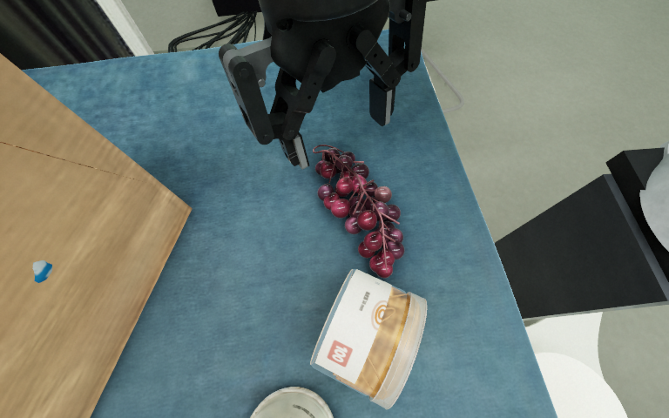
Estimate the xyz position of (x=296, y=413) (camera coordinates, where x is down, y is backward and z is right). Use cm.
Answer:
(13.9, -20.3, -2.6)

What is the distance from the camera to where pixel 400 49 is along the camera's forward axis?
235 mm

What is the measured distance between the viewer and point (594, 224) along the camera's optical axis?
1.173 feet

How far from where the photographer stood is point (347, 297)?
210 mm

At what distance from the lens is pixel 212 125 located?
37.5 centimetres

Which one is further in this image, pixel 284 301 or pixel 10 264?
pixel 284 301

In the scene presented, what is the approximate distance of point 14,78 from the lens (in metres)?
0.145

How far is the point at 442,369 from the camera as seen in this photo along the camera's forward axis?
0.861 ft

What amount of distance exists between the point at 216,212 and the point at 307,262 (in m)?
0.117

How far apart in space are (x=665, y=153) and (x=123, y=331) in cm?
57.4

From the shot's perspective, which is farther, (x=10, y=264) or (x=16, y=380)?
(x=16, y=380)

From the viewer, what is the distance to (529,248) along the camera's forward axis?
479 mm

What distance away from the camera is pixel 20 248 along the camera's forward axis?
169mm

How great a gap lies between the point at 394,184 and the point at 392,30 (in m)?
0.157

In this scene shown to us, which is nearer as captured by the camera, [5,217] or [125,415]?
[5,217]

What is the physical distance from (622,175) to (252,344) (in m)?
0.428

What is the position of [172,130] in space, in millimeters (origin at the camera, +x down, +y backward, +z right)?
(-98, -373, -203)
